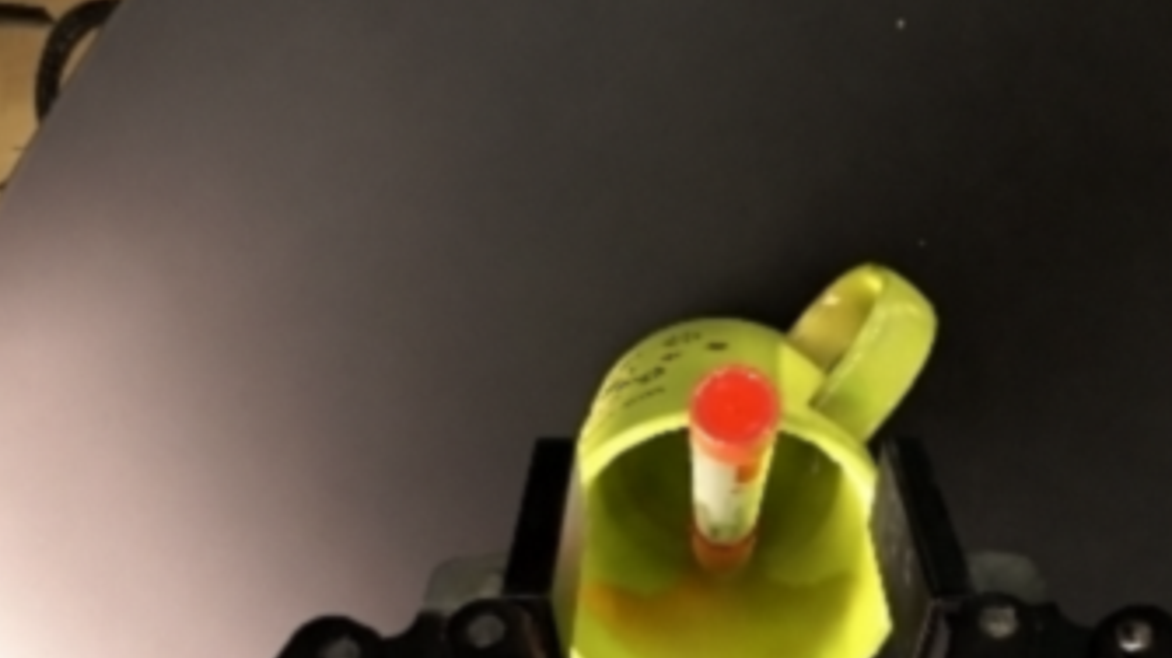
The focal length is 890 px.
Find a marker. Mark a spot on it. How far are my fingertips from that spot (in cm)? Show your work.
Where the fingertips would meet: at (729, 470), depth ≈ 15.2 cm
Marker: at (725, 519), depth ≈ 20.1 cm
Ahead = object depth - fingertip depth = 20.1 - 15.2 = 4.9 cm
Right of the fingertips ≈ 0.1 cm
Down from the fingertips ≈ 2.6 cm
Distance = √(ahead² + right² + down²) = √(4.9² + 0.1² + 2.6²) = 5.5 cm
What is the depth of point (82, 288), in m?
0.285
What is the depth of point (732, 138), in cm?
27.5
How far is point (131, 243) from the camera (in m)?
0.283
